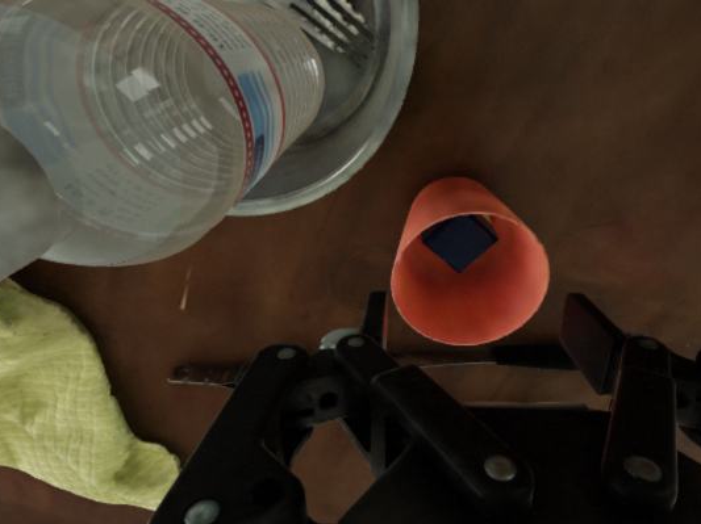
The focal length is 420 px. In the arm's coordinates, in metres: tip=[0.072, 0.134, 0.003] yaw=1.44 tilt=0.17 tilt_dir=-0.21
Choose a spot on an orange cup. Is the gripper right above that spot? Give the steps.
Orange cup: pixel (460, 301)
Spot straight below the gripper: (453, 234)
Offset right in the picture ≈ 0.006 m
Offset up in the picture ≈ -0.041 m
Picture right, in the arm's axes = (cos(yaw), sin(yaw)) = (cos(1.44), sin(1.44)) = (0.130, 0.991)
Picture up, in the arm's axes = (-sin(yaw), cos(yaw)) = (-0.991, 0.130)
Move = offset right × picture right + offset up × picture up = 0.006 × (0.130, 0.991) + (-0.041) × (-0.991, 0.130) = (0.041, 0.001) m
New position = tip + move = (0.072, 0.134) + (0.041, 0.001) = (0.113, 0.135) m
Distance to move = √(0.041² + 0.001²) = 0.041 m
Lined up (within 0.02 m)? 0.041 ≥ 0.02, so no
